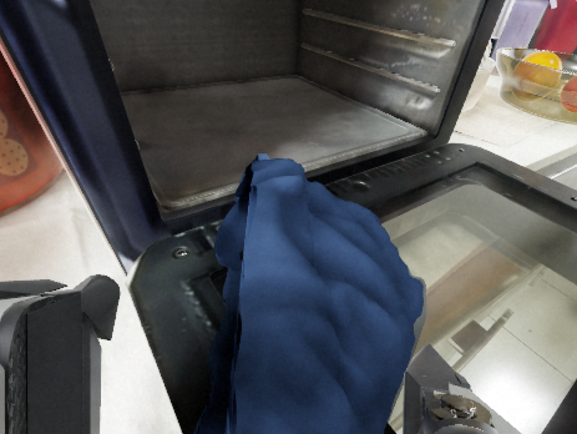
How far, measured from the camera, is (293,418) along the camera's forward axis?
7.2cm

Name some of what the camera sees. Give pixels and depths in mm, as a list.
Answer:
- blue cloth (299, 338): 86 mm
- glass fruit bowl (556, 105): 435 mm

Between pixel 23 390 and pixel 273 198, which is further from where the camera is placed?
pixel 273 198

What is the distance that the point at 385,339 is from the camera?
0.11m

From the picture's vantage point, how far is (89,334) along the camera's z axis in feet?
0.26

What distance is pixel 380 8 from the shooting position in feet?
1.02

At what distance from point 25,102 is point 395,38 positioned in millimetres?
337

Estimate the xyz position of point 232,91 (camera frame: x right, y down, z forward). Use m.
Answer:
(-0.064, -0.146, 0.380)

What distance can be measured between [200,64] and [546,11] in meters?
0.86

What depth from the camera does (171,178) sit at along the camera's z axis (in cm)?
21.7

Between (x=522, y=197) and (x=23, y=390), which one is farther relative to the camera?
(x=522, y=197)

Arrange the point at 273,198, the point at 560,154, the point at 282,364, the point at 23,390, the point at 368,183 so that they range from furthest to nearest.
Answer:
the point at 560,154 > the point at 368,183 > the point at 273,198 > the point at 282,364 > the point at 23,390

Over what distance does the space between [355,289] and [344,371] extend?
0.109ft

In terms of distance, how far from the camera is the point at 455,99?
0.912ft

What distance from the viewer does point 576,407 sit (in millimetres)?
104

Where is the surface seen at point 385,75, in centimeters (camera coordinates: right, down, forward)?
(10.6, -14.8, 32.6)

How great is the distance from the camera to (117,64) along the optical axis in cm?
34.2

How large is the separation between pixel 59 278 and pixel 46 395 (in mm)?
174
